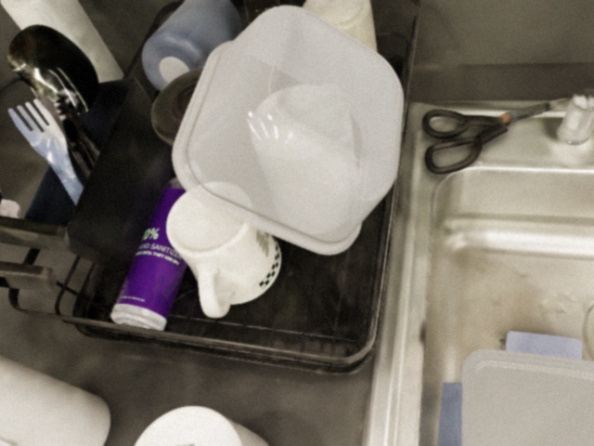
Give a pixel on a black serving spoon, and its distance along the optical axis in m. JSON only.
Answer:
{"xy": [51, 48], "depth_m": 0.408}

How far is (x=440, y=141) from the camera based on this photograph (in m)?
0.554

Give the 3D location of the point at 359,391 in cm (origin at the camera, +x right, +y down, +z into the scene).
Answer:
(5.6, 14.9, 43.1)

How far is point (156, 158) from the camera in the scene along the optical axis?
0.492m

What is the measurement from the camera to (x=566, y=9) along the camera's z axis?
1.722 feet

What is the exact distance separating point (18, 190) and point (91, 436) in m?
0.367

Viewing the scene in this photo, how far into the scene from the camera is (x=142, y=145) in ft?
1.543

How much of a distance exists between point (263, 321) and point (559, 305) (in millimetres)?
352

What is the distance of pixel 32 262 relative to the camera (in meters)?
0.428

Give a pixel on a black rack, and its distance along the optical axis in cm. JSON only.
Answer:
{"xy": [372, 310], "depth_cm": 34.2}

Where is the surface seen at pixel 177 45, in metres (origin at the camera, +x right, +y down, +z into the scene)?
(-0.119, -0.176, 0.487)

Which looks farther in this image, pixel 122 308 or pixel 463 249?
pixel 463 249

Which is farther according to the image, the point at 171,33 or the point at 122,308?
the point at 171,33

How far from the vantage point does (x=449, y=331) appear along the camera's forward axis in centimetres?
56.8

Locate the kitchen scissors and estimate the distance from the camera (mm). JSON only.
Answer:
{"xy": [495, 124], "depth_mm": 538}

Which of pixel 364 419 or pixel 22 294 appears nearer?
pixel 364 419

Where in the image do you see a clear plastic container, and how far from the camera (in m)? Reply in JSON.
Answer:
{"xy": [268, 135], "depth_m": 0.323}

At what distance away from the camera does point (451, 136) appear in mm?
545

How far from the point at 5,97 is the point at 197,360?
564mm

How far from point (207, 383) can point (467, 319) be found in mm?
309

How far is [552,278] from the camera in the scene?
0.580m
